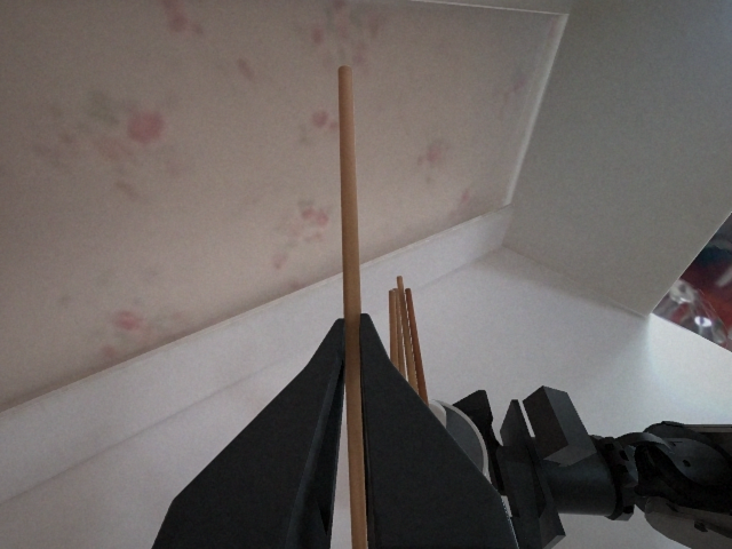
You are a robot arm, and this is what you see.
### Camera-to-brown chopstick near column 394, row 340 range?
223 mm

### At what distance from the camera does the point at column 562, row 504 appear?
244 mm

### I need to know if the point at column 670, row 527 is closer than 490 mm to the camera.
Yes

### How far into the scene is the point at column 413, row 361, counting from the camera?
247 mm

